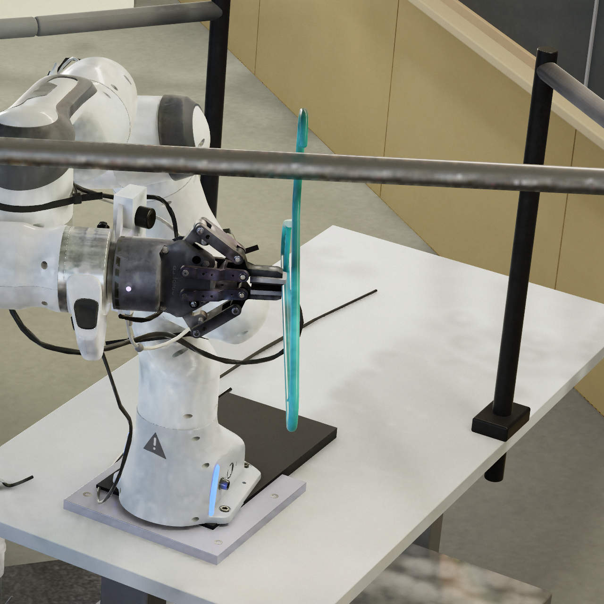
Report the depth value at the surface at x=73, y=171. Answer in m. 2.53
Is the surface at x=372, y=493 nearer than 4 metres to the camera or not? Yes
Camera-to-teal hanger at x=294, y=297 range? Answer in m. 2.04
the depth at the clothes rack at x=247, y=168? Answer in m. 2.07
